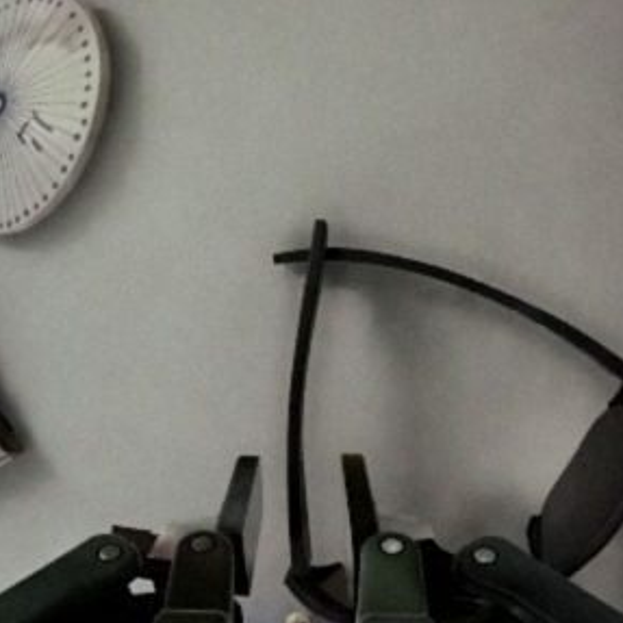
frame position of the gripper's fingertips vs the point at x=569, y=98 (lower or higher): Lower
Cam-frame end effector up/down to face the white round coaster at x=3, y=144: Up
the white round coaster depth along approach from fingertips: 3 centimeters
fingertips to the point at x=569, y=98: 15 centimeters
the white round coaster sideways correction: Left: 12 centimeters
